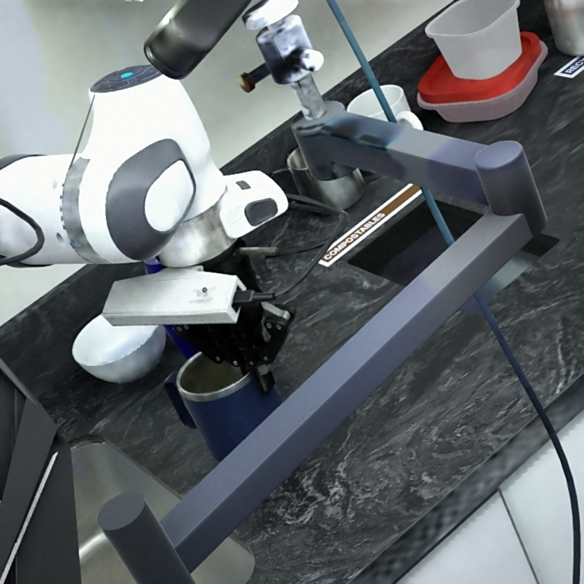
Q1. Between the surface at [41, 336] and the translucent plastic tub located at [456, 32], how far is it?
A. 0.69 meters
B. 0.23 meters
C. 0.48 meters
D. 0.33 meters
A1. A

Q2. Between the surface at [281, 264] and the red lidded plastic container located at [511, 93], how far is it?
A. 0.78 meters
B. 0.37 meters
A2. B

Q3. Between the surface at [293, 134] and the surface at [192, 78], how far is it?
A. 0.17 meters
B. 0.05 meters
C. 0.08 meters
D. 0.11 meters
A3. A

Q4. Between the surface at [303, 183] and the surface at [281, 407], how far is it?
A. 2.43 meters
B. 1.14 meters
A4. B

Q5. From where this photo was taken, how far away is the red lidded plastic container located at [511, 93]?
A. 0.91 meters
B. 1.77 meters
A5. B

Q6. How far away from the viewer does the translucent plastic tub located at [456, 32] sit?
A. 0.95 meters
B. 0.48 meters
C. 1.86 meters
D. 3.64 meters
A6. C

Q7. For this image, determine the depth of the surface at [329, 33].
A. 1.82 meters
B. 3.89 meters
A7. A

